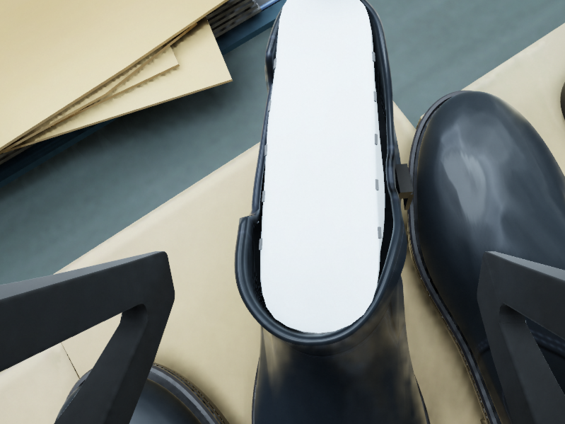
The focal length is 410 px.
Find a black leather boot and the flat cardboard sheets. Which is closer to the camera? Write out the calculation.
Black leather boot: pixel (327, 92), depth ≈ 11.3 cm
Flat cardboard sheets: pixel (44, 32), depth ≈ 34.1 cm
Depths: 11.3 < 34.1
Closer: black leather boot
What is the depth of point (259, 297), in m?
0.107
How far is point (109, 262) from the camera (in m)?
0.085
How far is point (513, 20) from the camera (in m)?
0.438
